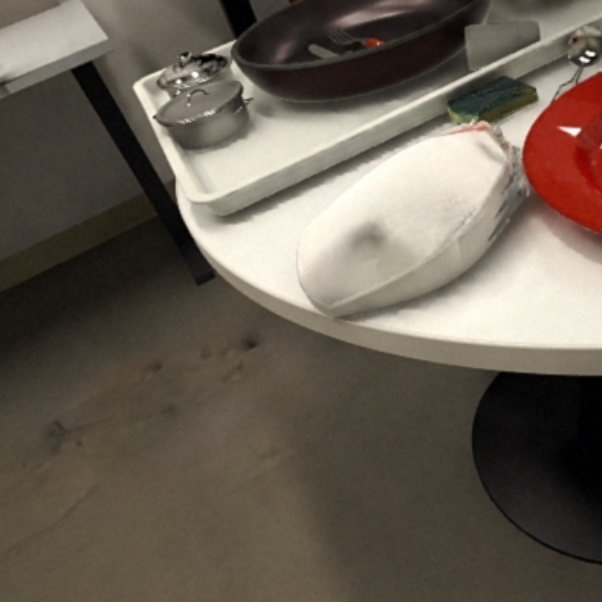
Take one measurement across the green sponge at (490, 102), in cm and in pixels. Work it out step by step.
Actual size ≈ 7.0 cm
Edge pixels: (453, 120), (528, 85)
Apparent size = √((528 − 453)² + (120 − 85)²) = 83 px
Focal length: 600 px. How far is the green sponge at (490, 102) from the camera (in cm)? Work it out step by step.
Distance = focal length × actual size / apparent size = 600 × 7.0 / 83 = 50.6 cm
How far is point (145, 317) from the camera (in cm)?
175.5
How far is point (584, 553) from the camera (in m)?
0.93
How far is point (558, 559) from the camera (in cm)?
94.1
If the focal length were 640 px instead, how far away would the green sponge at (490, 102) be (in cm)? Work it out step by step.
Distance = focal length × actual size / apparent size = 640 × 7.0 / 83 = 54.0 cm
